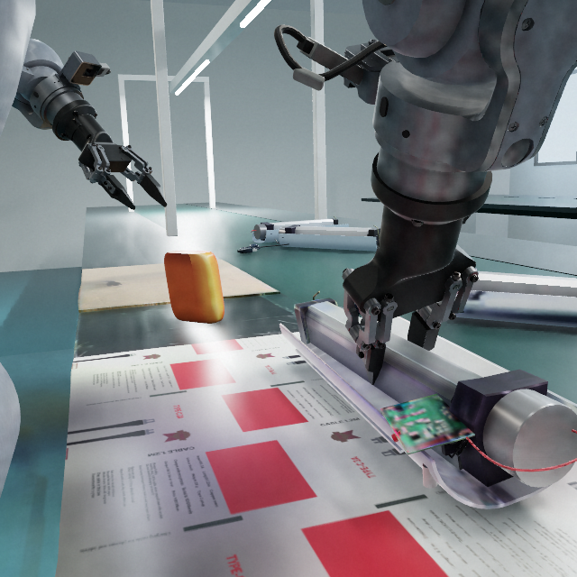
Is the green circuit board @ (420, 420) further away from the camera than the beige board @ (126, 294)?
No.
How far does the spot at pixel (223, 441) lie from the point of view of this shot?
Approx. 45.9 cm.
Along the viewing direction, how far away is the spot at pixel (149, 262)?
Approx. 152.1 cm.
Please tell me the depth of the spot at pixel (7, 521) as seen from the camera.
Approx. 169.4 cm.
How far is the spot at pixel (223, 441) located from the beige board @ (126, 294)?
Approx. 66.8 cm.
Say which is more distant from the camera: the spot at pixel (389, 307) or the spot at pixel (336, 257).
The spot at pixel (336, 257).
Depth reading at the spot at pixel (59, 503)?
Approx. 178.3 cm.
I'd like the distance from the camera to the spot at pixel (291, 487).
Approx. 38.7 cm.
